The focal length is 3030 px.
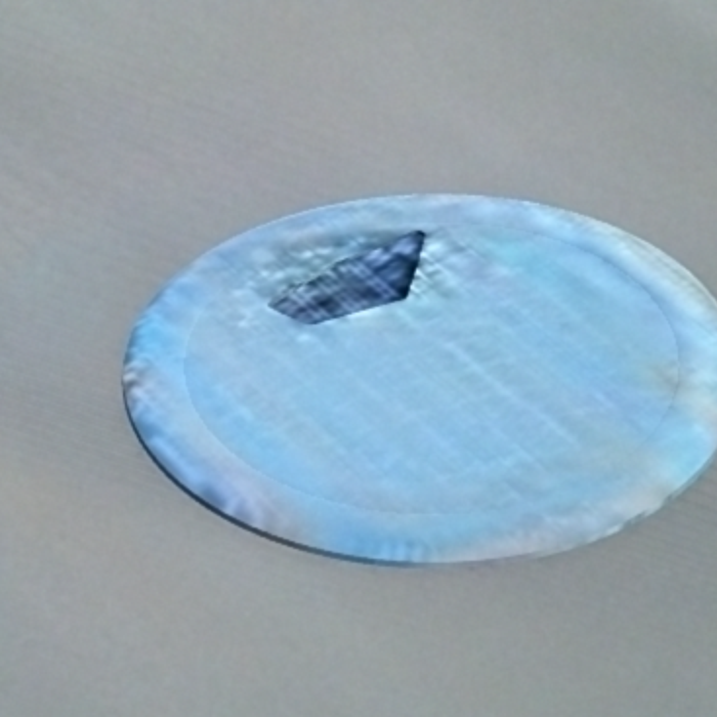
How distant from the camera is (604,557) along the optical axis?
1.137 feet

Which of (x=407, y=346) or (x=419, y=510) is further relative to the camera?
(x=407, y=346)

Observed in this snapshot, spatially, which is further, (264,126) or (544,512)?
(264,126)

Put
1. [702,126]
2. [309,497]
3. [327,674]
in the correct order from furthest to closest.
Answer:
1. [702,126]
2. [309,497]
3. [327,674]

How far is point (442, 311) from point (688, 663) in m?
0.069

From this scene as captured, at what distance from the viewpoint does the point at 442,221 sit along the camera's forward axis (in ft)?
1.309

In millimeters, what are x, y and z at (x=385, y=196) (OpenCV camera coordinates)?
(4, -22, 407)

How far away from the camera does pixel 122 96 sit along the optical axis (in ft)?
1.406

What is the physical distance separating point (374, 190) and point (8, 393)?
63mm

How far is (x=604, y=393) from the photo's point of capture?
1.209ft

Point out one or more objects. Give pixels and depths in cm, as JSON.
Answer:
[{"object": "round disc", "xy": [342, 338], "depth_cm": 37.9}]

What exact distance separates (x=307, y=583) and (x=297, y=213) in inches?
2.89

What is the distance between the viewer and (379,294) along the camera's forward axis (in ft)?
1.270

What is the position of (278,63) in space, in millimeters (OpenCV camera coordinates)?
(-12, -42, 435)

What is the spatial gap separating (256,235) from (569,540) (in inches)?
2.84

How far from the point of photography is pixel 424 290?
0.387 m

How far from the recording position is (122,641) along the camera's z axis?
0.336 meters

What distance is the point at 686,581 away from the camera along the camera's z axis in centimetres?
34.3
